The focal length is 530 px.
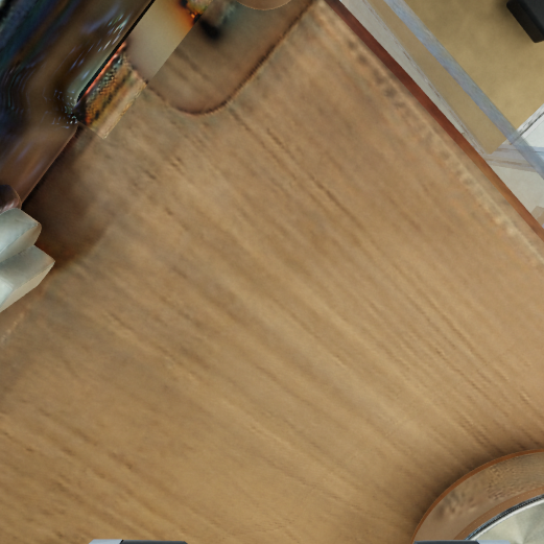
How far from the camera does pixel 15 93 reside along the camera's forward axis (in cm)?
10.4

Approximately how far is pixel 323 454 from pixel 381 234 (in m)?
0.074

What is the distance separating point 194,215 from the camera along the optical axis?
0.145 metres

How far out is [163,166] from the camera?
0.142m

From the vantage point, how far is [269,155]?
0.142 m

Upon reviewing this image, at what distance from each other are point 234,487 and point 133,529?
3.6 centimetres

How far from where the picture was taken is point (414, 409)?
0.163 metres

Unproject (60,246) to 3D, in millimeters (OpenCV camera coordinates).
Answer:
(-55, -6, 147)

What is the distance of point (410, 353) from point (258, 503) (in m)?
0.072

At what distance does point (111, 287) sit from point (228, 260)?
3.3 cm

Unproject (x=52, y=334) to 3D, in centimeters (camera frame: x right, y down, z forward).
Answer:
(-6.0, 1.8, 15.3)

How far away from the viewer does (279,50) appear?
136 mm

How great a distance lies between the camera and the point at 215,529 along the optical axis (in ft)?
0.565

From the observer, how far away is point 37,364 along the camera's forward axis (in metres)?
0.155

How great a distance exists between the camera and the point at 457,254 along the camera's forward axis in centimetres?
15.0

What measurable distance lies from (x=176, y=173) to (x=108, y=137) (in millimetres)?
18

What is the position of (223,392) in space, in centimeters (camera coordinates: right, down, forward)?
(-1.4, 3.7, 15.9)
